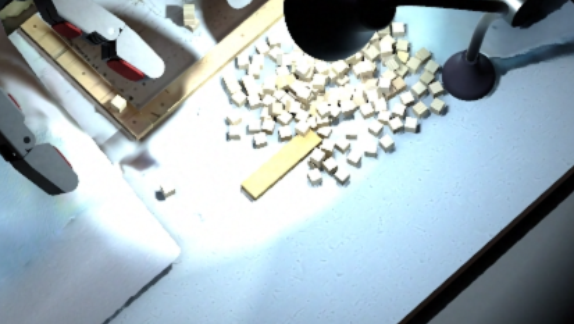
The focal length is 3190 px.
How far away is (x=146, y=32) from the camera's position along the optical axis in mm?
2844

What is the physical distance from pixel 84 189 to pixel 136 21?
7.80 inches

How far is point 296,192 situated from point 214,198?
0.234ft

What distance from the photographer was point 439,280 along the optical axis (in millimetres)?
2739

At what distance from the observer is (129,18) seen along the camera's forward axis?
9.352ft

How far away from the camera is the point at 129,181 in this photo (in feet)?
9.126

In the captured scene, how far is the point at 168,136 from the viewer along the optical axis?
2.800 metres

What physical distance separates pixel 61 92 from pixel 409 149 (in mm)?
311

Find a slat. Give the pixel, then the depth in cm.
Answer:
(282, 163), 277.9 cm

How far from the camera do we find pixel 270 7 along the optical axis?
2845 mm

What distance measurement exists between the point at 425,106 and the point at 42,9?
0.357m

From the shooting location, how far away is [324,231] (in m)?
2.759

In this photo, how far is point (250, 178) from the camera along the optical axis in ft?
9.097

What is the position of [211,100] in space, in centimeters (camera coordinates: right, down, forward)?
(-6.6, -5.4, 281.5)

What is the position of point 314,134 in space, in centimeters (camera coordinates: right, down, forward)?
(2.4, -2.4, 279.1)
